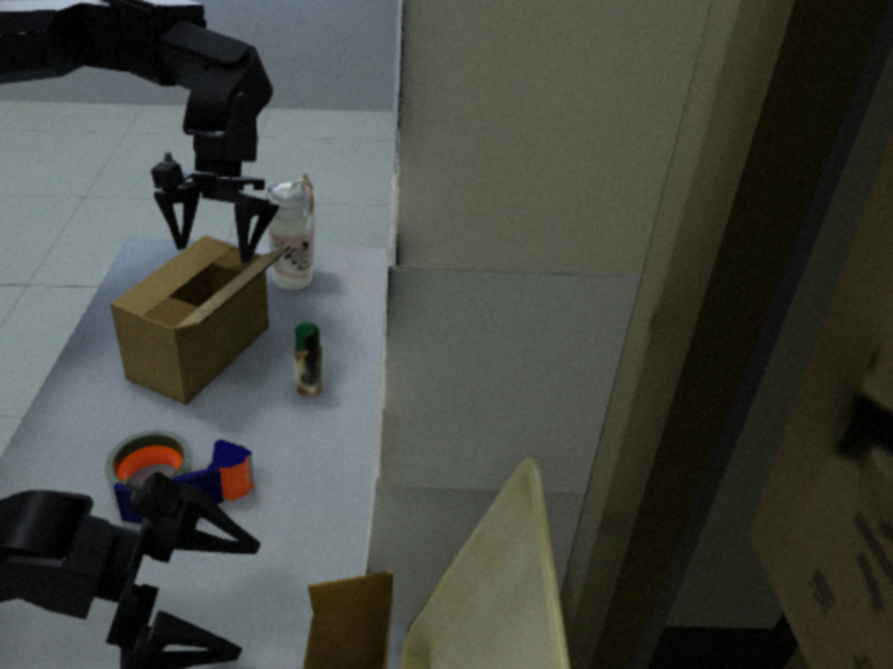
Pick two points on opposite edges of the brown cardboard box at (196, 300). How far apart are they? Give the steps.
True span ≈ 16.5 cm
Edge pixels: (162, 265), (243, 350)
Span in pixels = √((243 - 162)² + (350 - 265)²) = 117 px
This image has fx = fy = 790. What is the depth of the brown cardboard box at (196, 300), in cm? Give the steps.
Depth = focal length × true span / span in pixels = 790 × 16.5 / 117 = 111.4 cm
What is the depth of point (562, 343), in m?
0.580
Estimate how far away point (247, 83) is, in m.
0.948
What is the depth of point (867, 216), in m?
0.333
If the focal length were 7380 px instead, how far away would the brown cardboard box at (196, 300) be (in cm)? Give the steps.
Depth = focal length × true span / span in pixels = 7380 × 16.5 / 117 = 1040.8 cm
